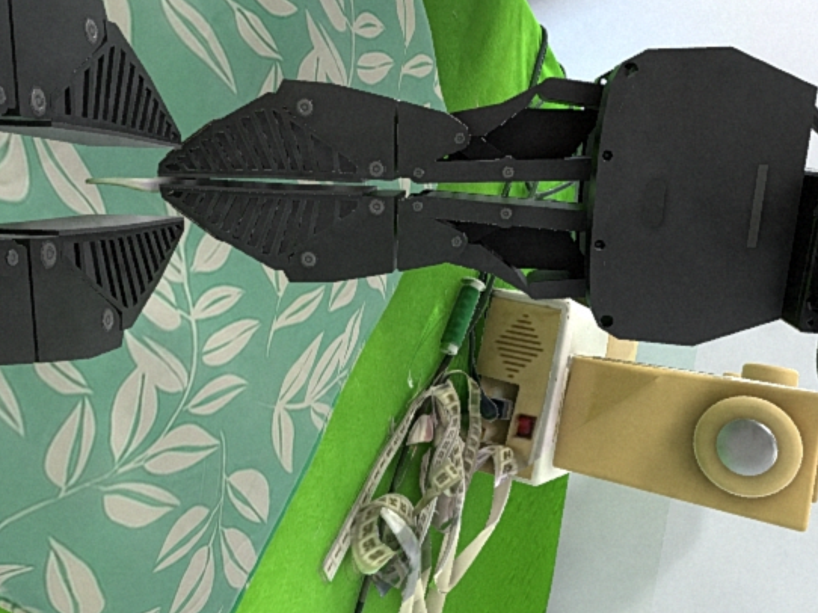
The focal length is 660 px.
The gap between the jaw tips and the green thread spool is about 0.371 m.
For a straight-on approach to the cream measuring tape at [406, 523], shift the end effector 0.067 m to the right and 0.240 m down.
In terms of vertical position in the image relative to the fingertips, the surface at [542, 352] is further down.
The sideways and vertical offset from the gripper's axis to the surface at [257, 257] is 0.031 m to the right and 0.024 m down.
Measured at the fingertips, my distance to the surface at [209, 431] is 0.164 m.
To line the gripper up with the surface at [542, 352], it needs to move 0.183 m to the right.
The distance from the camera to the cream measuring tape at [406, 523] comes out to 0.480 m.
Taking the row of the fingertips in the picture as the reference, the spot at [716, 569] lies below it.
